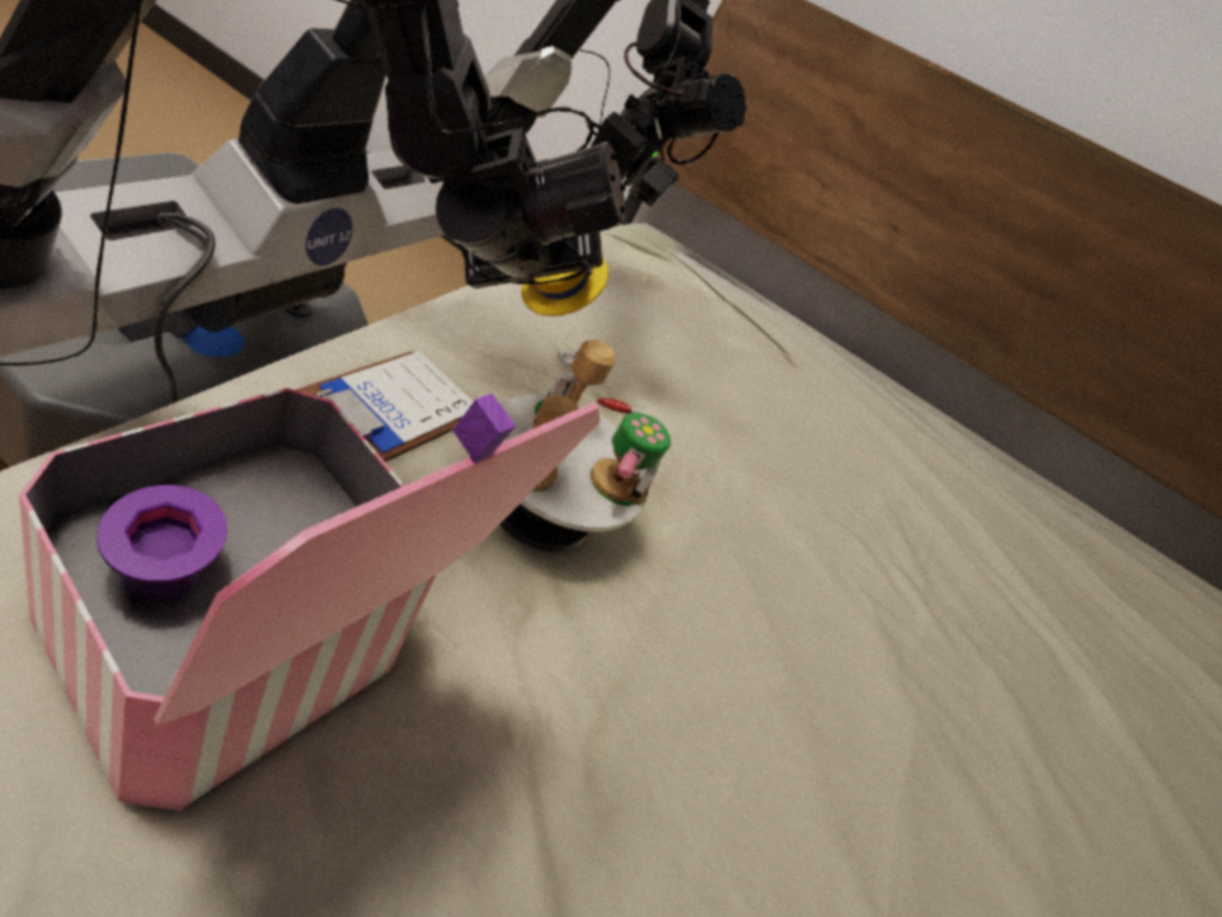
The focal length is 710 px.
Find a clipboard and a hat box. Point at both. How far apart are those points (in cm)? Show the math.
Clipboard: at (354, 405), depth ≈ 76.3 cm
Hat box: at (153, 691), depth ≈ 43.3 cm
Gap across the image ≈ 16.5 cm
Depth gap = 76.3 − 43.3 = 33.0 cm
Straight-line distance = √(gap across the image² + depth gap²) = √(16.5² + 33.0²) = 36.9 cm
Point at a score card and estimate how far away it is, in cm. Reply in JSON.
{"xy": [401, 401], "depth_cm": 80.7}
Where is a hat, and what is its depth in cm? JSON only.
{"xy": [183, 531], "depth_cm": 49.2}
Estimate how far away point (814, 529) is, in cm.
92.0
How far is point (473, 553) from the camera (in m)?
0.693
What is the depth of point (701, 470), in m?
0.928
